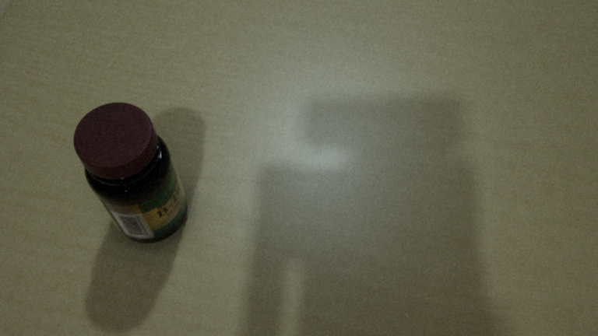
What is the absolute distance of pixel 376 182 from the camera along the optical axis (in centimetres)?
38.7

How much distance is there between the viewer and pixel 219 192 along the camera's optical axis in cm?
38.2

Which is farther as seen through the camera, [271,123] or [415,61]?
[415,61]

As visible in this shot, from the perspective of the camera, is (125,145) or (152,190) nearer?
(125,145)

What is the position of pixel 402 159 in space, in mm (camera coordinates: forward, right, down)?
(396, 72, -6)

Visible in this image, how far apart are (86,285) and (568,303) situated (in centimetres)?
29.3

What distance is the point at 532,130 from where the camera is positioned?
0.409m

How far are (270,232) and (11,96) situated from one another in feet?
0.716

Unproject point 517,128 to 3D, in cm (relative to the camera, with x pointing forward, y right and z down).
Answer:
(40.9, 15.6, -2.8)

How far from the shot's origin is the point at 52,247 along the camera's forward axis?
361 millimetres

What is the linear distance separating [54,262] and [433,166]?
254mm

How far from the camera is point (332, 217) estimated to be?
374mm

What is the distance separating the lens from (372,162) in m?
0.394

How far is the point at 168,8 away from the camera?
0.461 metres

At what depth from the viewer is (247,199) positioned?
37.9cm

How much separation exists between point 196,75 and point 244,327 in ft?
0.630

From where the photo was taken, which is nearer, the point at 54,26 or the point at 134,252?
the point at 134,252

